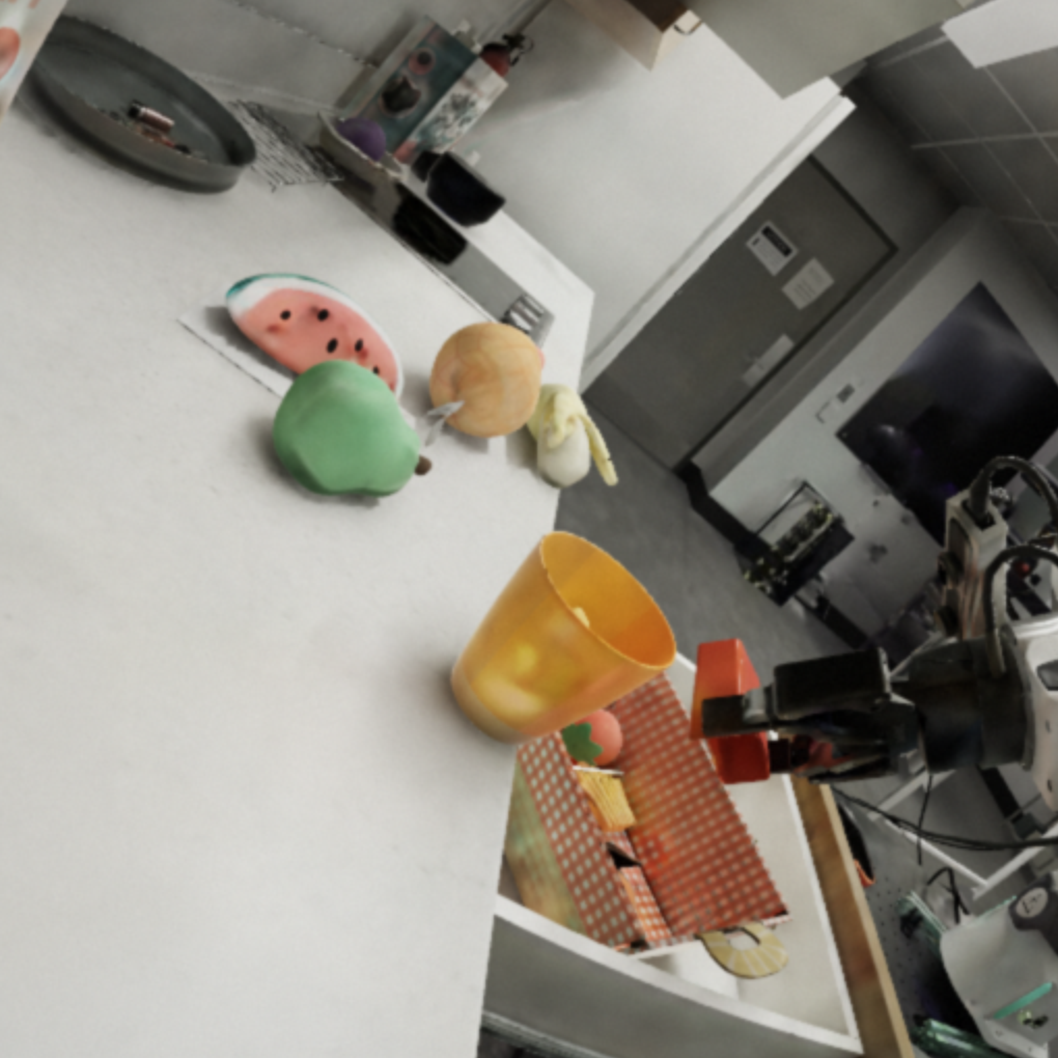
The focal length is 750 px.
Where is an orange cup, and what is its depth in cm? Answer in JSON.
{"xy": [513, 700], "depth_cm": 30.2}
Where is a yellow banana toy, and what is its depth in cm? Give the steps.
Location: (561, 426)
Opposite edges: (537, 444), (597, 430)
Size in pixels = √((597 − 537)² + (444 − 430)²) = 62 px
Actual size ≈ 5.2 cm
Depth = focal length × actual size ÷ size in pixels = 750 × 5.2 ÷ 62 = 62.9 cm
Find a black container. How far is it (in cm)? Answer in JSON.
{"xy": [461, 200], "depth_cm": 113.3}
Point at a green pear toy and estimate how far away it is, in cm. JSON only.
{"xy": [337, 426], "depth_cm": 33.1}
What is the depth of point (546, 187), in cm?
178.2
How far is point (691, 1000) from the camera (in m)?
0.354
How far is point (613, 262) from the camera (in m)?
1.858
